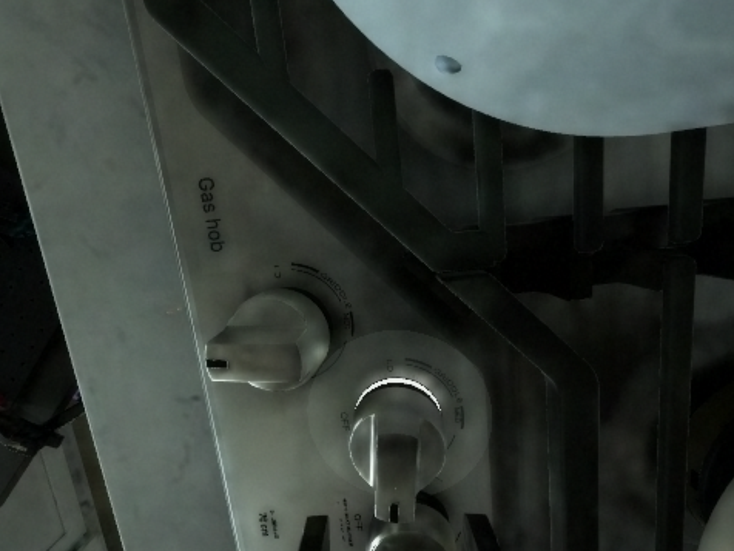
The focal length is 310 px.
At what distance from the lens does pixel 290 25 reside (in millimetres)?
157

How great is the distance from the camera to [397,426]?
11.7cm

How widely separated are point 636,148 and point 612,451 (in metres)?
0.18

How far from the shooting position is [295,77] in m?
0.16

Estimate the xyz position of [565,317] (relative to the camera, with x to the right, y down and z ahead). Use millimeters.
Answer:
(117, 24, 178)

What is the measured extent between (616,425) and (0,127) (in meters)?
0.62

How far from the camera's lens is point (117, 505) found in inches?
7.28

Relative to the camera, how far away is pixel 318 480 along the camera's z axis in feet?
0.55

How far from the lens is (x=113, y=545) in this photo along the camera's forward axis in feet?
4.35

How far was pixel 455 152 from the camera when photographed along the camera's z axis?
0.16 metres

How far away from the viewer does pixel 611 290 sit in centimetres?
17.4

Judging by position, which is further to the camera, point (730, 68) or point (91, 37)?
point (91, 37)

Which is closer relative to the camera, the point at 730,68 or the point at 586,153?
the point at 730,68

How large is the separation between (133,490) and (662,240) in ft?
0.95

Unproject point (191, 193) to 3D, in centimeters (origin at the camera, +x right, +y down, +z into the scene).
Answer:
(-8.1, -3.9, 14.8)

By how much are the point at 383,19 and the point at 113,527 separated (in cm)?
194.5

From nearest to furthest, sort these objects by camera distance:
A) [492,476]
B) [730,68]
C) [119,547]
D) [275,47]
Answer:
[730,68], [275,47], [492,476], [119,547]
